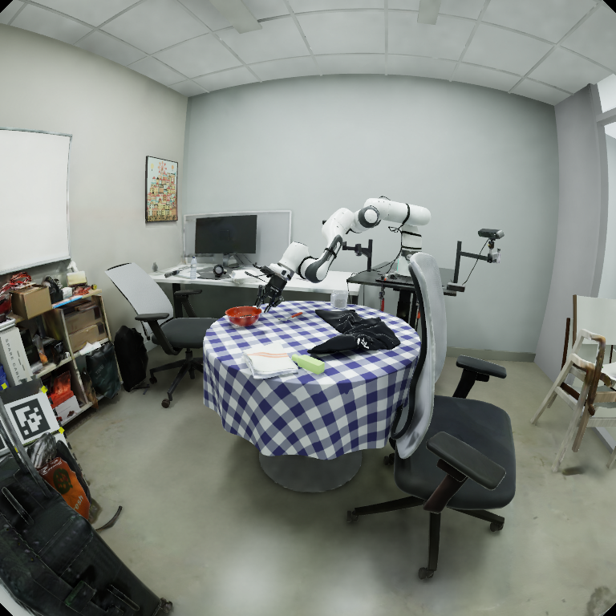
Query: Distance of the desk chair at (156, 314) from the lens (m)? Answer in a sentence.
Result: The desk chair at (156, 314) sits about 1.66m away.
Query: Estimate the camera's range to the red bowl at (249, 322). [m] Answer in a sentence.
Result: It's about 1.24m away.
Query: Is the black bag at (133, 354) more in the foreground than the office chair at (472, 454)?
Result: no
Query: Depth to the wooden chair at (586, 331), please. [m] Tell me briefly.
Result: 1.09m or so.
